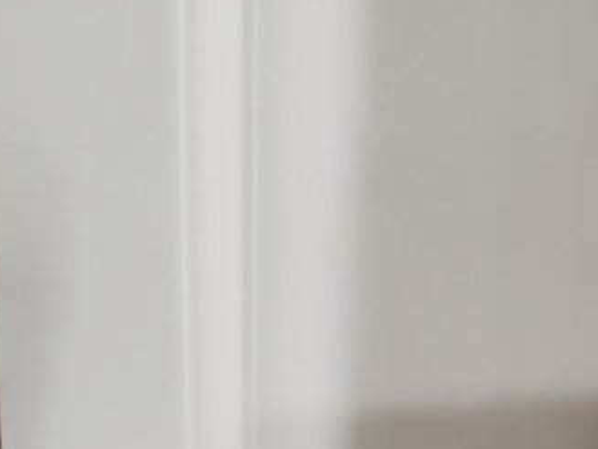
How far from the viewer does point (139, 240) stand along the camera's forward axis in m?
0.13

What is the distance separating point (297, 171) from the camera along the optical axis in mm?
176

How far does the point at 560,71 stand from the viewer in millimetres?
176

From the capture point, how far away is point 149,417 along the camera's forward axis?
5.17 inches

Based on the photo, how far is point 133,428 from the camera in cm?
13.2

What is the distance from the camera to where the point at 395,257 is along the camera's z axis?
18.2 centimetres

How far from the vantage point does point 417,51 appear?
0.17 metres

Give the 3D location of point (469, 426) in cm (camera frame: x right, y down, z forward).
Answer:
(2.2, 2.6, 19.2)

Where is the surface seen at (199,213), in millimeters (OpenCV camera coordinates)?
(-9, -1, 130)

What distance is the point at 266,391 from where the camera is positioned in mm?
185

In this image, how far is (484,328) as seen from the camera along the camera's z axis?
7.36 inches

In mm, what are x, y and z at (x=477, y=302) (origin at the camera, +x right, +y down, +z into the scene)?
(22, 10, 185)
